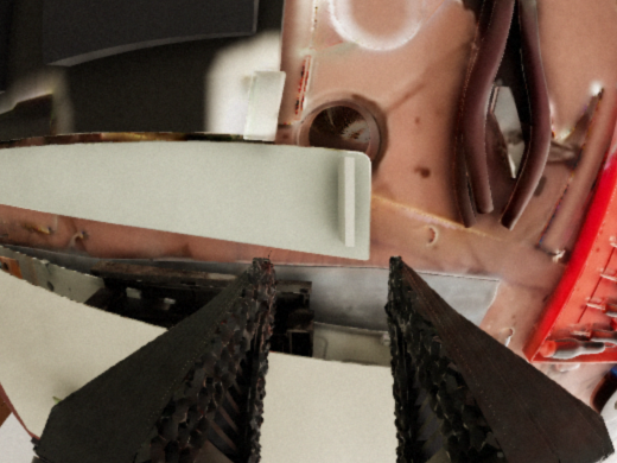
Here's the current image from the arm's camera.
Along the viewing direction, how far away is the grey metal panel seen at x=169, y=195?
158 millimetres
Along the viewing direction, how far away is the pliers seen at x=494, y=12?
109 millimetres
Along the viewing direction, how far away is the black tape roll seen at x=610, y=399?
170 millimetres
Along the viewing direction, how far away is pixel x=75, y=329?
150 millimetres
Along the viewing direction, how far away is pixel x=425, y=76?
131 millimetres
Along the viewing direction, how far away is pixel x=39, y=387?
178 millimetres
